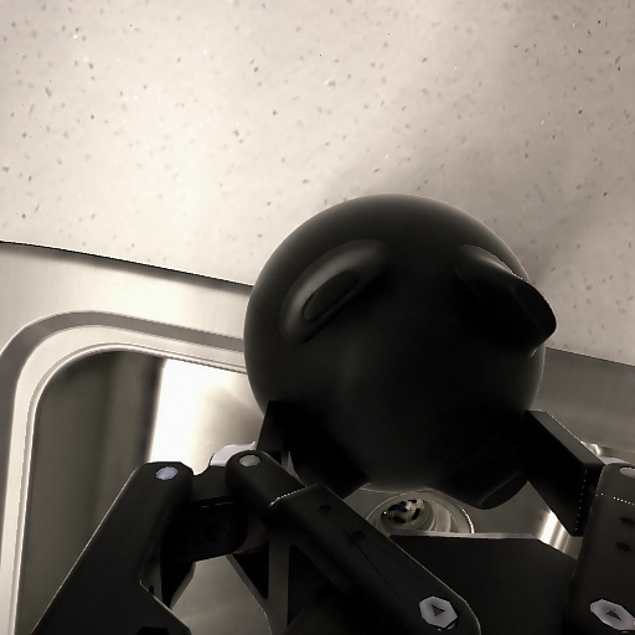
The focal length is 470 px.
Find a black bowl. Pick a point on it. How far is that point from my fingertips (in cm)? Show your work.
Where the fingertips would meet: at (398, 418), depth ~ 16.9 cm
Black bowl: at (429, 385), depth ~ 14.1 cm
Ahead = object depth - fingertip depth = 14.1 - 16.9 = -2.8 cm
Right of the fingertips ~ 0.5 cm
Down from the fingertips ~ -1.6 cm
Total distance = sqrt(ahead**2 + right**2 + down**2) = sqrt((-2.8)**2 + 0.5**2 + (-1.6)**2) = 3.3 cm
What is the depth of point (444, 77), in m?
0.228
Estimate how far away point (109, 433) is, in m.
0.375
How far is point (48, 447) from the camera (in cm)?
28.7
